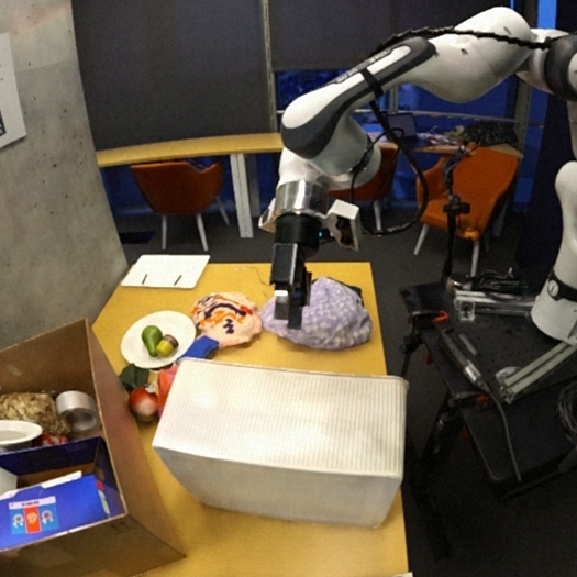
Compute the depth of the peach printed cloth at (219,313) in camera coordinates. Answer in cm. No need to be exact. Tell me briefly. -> The camera is 103 cm from the peach printed cloth at (219,313).
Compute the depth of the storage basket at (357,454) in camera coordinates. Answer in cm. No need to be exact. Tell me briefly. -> The camera is 45 cm from the storage basket at (357,454).
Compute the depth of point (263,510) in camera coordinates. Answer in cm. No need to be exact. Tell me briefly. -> The camera is 62 cm from point (263,510).
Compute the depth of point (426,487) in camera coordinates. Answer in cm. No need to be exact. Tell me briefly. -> The camera is 119 cm from point (426,487).
